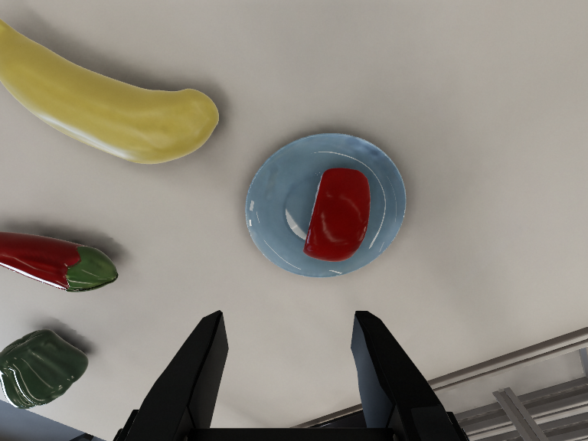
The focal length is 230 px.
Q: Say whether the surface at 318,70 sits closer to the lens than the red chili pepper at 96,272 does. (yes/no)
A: yes
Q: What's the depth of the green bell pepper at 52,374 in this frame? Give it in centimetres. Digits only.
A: 18.1
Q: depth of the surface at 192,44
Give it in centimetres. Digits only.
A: 10.7
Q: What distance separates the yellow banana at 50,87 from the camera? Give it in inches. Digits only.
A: 3.5
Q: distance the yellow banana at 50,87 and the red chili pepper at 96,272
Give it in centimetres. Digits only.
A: 10.2
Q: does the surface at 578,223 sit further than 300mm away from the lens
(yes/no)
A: no
